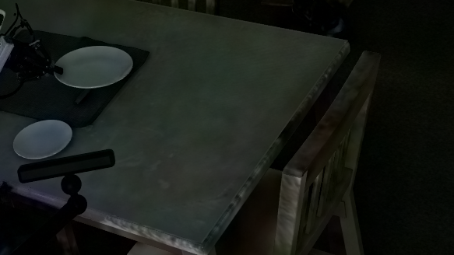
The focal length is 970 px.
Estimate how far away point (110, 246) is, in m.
3.031
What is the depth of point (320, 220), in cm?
223.9
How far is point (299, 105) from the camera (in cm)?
227.7
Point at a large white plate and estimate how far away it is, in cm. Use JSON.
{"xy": [107, 63], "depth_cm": 245.2}
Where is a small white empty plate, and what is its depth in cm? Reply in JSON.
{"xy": [49, 141], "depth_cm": 229.1}
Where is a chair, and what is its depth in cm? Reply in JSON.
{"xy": [279, 249], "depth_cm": 208.0}
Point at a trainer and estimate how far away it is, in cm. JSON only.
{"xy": [318, 12], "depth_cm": 384.0}
